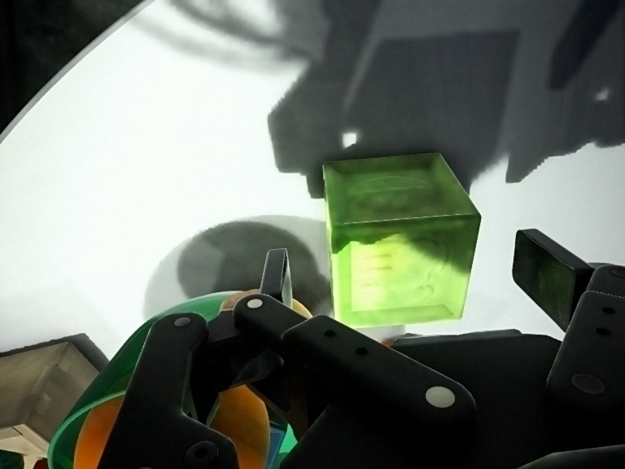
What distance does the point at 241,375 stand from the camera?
0.376 ft

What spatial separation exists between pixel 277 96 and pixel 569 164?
140 mm

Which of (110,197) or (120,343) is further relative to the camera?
(120,343)

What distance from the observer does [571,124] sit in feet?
0.618

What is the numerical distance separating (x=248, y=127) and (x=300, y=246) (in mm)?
69

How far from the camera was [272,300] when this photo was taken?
0.378 ft

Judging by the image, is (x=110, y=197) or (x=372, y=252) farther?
(x=110, y=197)

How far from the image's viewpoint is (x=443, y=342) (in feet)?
0.318

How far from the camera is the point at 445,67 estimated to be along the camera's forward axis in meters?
0.172

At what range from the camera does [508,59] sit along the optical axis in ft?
0.562

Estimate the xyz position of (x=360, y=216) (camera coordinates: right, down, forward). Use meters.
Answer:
(0.018, -0.007, 0.162)

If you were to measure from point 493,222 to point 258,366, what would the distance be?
6.10 inches

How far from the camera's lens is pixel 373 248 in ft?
0.524

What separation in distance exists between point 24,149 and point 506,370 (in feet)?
0.672

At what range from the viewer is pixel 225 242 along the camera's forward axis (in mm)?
220

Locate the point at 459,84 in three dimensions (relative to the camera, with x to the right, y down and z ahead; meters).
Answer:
(0.061, -0.062, 0.176)

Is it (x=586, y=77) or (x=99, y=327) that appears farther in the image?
(x=99, y=327)

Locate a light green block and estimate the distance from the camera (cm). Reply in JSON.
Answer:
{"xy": [389, 275], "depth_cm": 16.7}
